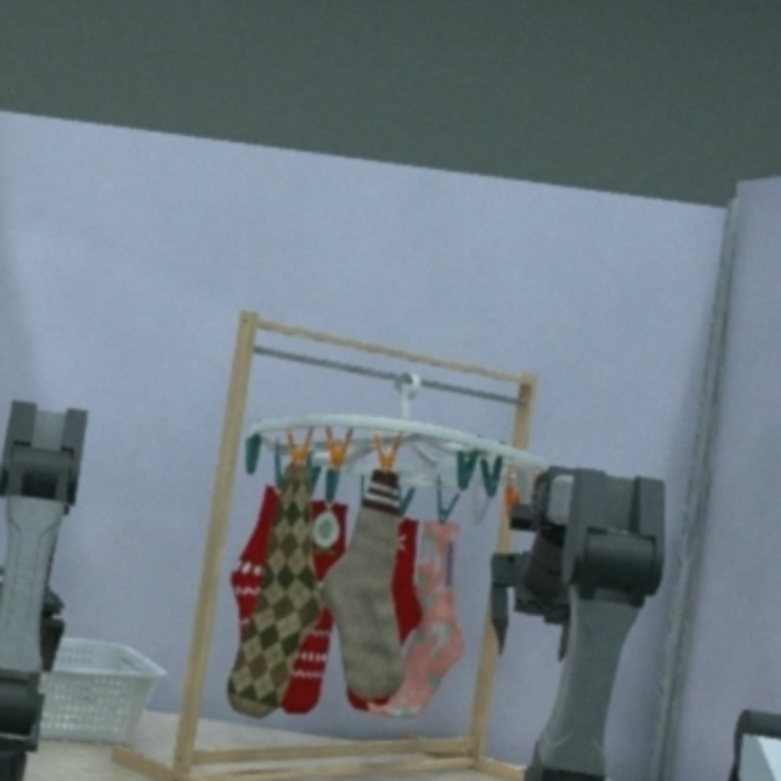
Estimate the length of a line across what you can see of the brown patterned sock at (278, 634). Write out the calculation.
Physical size ≈ 27.5 cm
Edges: (256, 718), (311, 511)
Size in pixels = √((311 − 256)² + (718 − 511)²) = 214 px
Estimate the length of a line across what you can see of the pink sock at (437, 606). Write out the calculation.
Physical size ≈ 27.5 cm
Edges: (403, 718), (457, 541)
Size in pixels = √((457 − 403)² + (718 − 541)²) = 185 px
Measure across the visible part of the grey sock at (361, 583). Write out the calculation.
Physical size ≈ 23.8 cm
Edges: (359, 509), (366, 700)
Size in pixels = √((366 − 359)² + (700 − 509)²) = 191 px
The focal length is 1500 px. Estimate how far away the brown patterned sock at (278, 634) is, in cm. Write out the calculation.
Distance = focal length × physical size ÷ size in pixels = 1500 × 27.5 ÷ 214 = 192.8 cm
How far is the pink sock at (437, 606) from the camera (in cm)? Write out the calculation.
Distance = focal length × physical size ÷ size in pixels = 1500 × 27.5 ÷ 185 = 223.0 cm
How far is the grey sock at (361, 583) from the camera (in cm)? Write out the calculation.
Distance = focal length × physical size ÷ size in pixels = 1500 × 23.8 ÷ 191 = 186.9 cm
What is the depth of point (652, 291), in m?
2.385
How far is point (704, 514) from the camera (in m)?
2.347
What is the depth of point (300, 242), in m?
2.409
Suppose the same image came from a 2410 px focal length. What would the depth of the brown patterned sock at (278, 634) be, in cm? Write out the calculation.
Distance = focal length × physical size ÷ size in pixels = 2410 × 27.5 ÷ 214 = 309.7 cm
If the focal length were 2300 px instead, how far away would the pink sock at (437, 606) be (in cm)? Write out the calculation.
Distance = focal length × physical size ÷ size in pixels = 2300 × 27.5 ÷ 185 = 341.9 cm
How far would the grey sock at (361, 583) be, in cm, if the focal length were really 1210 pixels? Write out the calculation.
Distance = focal length × physical size ÷ size in pixels = 1210 × 23.8 ÷ 191 = 150.8 cm
